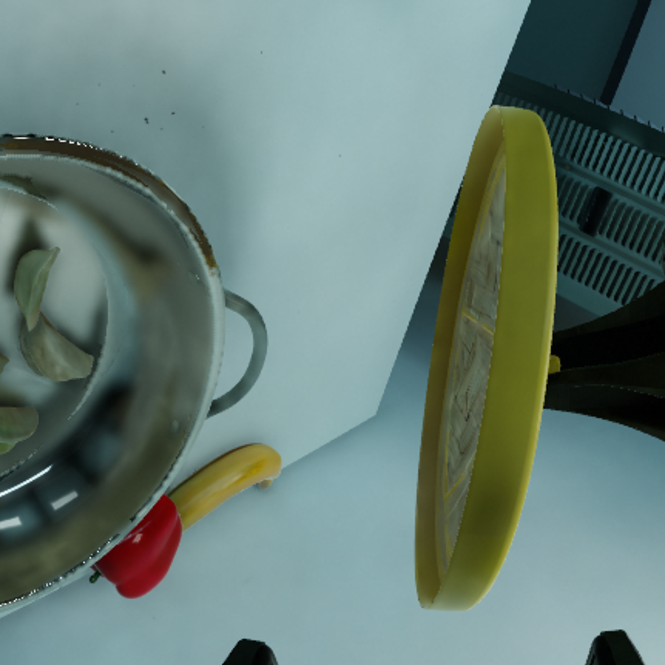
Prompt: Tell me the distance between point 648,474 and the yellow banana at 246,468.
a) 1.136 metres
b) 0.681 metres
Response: b)

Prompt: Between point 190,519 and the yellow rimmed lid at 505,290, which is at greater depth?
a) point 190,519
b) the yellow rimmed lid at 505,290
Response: a)

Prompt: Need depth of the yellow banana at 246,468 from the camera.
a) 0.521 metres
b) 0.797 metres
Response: a)

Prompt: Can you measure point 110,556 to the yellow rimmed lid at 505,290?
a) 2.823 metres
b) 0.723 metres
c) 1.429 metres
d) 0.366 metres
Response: d)

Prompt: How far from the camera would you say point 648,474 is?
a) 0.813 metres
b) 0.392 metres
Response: a)

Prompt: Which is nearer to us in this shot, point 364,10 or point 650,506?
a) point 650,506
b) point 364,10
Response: b)

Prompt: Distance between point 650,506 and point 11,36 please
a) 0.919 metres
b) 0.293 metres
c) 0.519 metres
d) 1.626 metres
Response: a)

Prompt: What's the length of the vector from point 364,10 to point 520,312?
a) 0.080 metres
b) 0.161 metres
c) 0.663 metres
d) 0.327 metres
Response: d)

